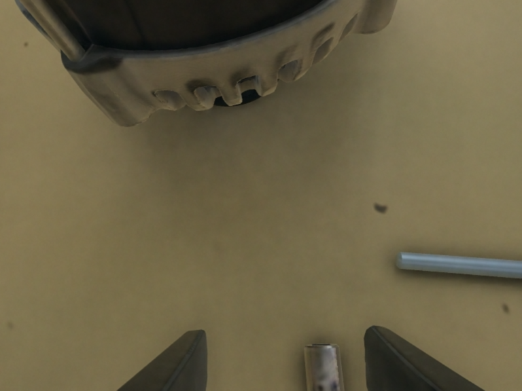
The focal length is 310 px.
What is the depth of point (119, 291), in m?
0.131
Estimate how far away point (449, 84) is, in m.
0.151
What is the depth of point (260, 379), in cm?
11.3
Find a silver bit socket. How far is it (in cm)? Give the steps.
Pixel: (325, 361)
Opposite edges: (305, 369), (341, 366)
Span in the image = sqrt((341 - 305)^2 + (369 - 366)^2) = 36 px
Real span: about 1.2 cm
Distance = focal length * real span / span in the image = 310 * 1.2 / 36 = 10.3 cm
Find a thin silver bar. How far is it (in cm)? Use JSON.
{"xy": [487, 267], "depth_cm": 11.3}
